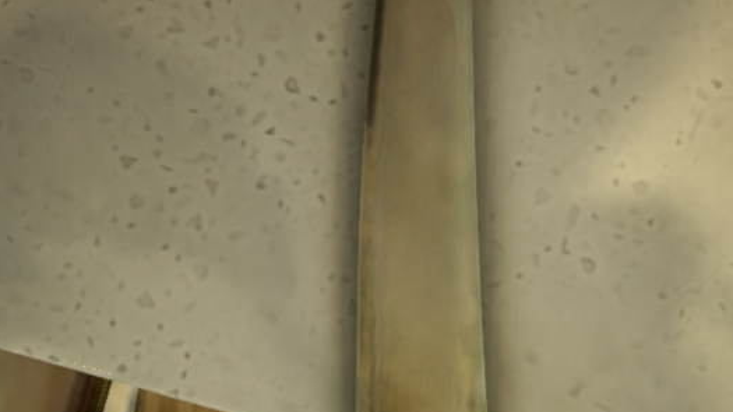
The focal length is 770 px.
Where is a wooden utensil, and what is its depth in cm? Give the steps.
Pixel: (423, 83)
Edges: (357, 270), (478, 270)
Size in pixels = 478 − 357 = 121 px
True size ≈ 2.5 cm
Distance from the camera = focal length × true size ÷ size in pixels = 770 × 2.5 ÷ 121 = 15.9 cm
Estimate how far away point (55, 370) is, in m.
0.29
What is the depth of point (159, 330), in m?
0.17
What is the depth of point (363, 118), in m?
0.17
